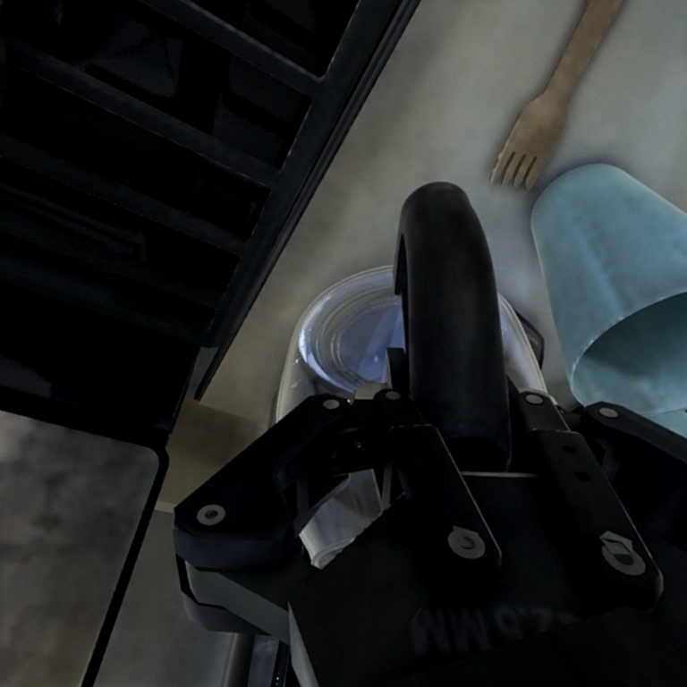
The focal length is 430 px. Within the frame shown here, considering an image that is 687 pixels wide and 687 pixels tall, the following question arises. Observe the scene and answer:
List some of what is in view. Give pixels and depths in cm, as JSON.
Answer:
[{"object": "wooden fork", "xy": [543, 126], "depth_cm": 23.6}, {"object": "gas stove", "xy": [360, 37], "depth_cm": 18.0}]

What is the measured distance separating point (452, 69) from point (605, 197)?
10.2 centimetres

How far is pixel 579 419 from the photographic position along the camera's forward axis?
12.5cm

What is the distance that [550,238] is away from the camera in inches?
9.30

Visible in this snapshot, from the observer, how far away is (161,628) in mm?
353

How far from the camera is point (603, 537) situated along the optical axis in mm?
74

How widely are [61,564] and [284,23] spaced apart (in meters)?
0.30

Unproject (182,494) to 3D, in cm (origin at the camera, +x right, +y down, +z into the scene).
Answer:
(-15.1, 14.1, 40.3)

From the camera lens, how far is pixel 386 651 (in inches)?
2.46

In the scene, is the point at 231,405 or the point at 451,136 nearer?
the point at 451,136

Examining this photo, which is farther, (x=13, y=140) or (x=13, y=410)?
(x=13, y=410)

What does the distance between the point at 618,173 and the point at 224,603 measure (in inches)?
10.81

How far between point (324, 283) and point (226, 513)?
0.831 feet

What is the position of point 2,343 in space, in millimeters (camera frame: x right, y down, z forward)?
(-229, 0, 289)

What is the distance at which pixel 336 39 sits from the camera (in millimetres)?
212

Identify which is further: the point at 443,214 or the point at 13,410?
the point at 13,410

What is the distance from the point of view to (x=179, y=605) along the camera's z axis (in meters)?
0.37

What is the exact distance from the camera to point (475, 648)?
62 mm
